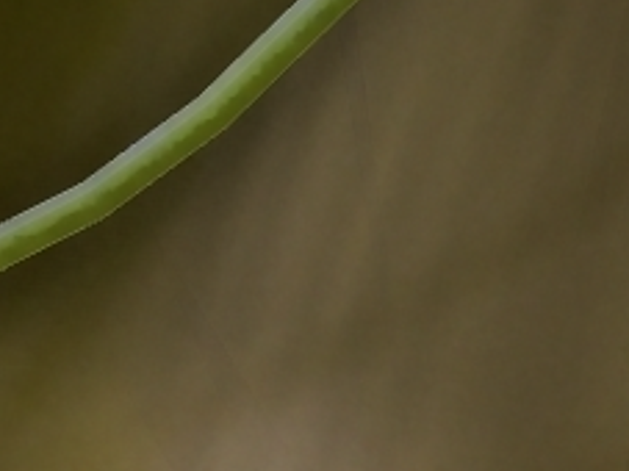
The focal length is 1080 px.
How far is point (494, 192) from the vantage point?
0.161 metres

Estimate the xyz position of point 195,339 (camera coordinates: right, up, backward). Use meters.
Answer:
(-0.016, -0.014, -0.145)

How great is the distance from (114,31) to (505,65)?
0.189ft

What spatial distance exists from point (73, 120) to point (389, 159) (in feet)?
0.148

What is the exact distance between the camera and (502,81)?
0.544 feet

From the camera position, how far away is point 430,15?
0.165 meters

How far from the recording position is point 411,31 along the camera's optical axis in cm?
16.4

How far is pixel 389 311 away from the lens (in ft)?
0.503

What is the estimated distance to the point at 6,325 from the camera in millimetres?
139

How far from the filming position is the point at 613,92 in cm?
17.0

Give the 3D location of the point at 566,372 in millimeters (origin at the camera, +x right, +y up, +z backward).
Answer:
(33, -18, -158)

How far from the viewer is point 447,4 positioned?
0.546 ft

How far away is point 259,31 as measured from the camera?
15.8cm

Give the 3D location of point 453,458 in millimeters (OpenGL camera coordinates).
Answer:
(18, -29, -151)
